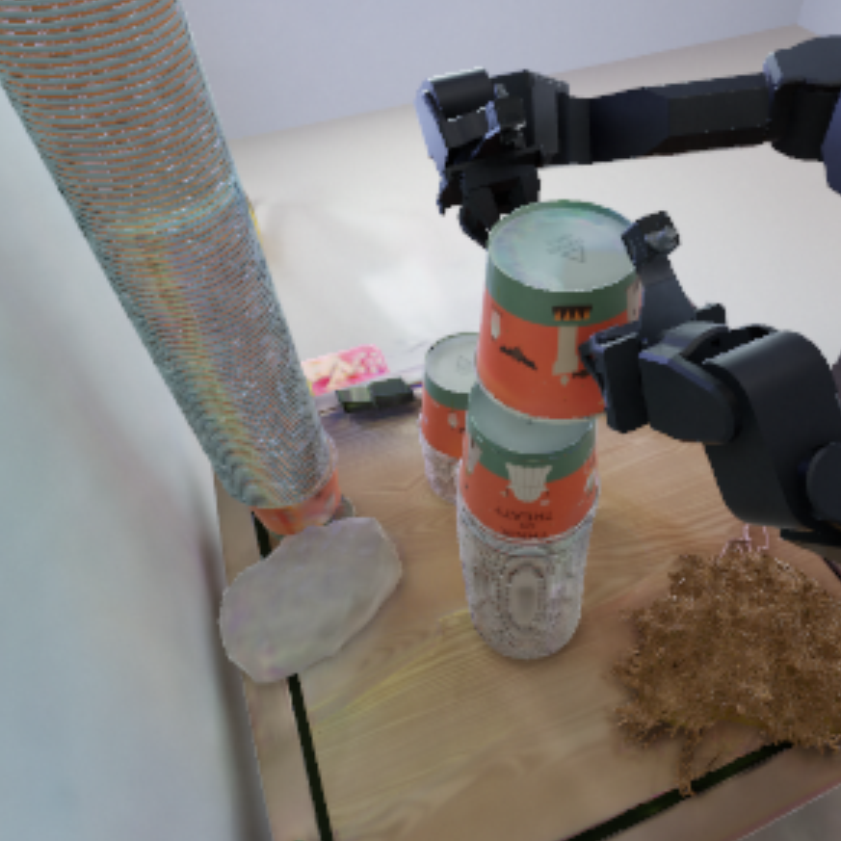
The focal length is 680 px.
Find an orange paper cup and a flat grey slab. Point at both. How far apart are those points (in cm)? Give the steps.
Orange paper cup: at (533, 486), depth ≈ 66.3 cm
Flat grey slab: at (264, 622), depth ≈ 95.0 cm
Offset in the image plane ≈ 41.6 cm
Depth offset = 95.0 - 66.3 = 28.7 cm
Straight-line distance = sqrt(offset in the image plane^2 + depth offset^2) = sqrt(41.6^2 + 28.7^2) = 50.5 cm
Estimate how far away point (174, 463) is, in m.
1.16
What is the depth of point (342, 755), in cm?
89.0
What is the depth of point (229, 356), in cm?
76.7
